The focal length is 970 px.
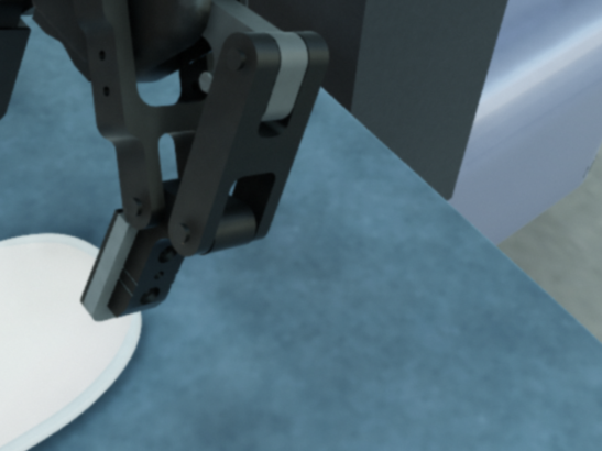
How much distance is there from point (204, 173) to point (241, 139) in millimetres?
14

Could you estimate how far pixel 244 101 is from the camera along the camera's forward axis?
0.217 meters

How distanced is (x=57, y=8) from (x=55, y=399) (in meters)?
0.129

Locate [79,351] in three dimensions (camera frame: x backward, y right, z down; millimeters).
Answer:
(-329, -74, 42)

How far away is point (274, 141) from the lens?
232 mm

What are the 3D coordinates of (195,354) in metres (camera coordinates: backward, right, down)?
(-0.336, -0.036, 0.045)

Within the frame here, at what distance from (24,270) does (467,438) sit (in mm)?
165

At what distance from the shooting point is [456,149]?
2.499 feet

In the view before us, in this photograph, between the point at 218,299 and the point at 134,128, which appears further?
the point at 218,299

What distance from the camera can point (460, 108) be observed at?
71.7 centimetres

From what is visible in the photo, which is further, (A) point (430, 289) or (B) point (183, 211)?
(A) point (430, 289)

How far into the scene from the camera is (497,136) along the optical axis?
3.015 feet

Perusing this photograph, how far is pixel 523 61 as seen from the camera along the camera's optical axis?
0.929m

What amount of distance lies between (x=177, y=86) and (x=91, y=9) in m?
0.176

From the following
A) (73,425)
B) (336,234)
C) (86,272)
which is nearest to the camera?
(73,425)

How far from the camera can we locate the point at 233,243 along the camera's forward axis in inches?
9.66

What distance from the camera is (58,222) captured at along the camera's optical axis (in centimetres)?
36.7

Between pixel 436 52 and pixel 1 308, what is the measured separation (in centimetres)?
38.2

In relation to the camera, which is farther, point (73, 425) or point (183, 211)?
point (73, 425)

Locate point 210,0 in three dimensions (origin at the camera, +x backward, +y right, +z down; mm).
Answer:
(-230, -22, -54)

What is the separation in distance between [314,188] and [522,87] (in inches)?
23.24

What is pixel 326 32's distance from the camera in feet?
1.937

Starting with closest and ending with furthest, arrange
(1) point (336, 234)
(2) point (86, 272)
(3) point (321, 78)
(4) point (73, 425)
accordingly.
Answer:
(3) point (321, 78)
(4) point (73, 425)
(2) point (86, 272)
(1) point (336, 234)
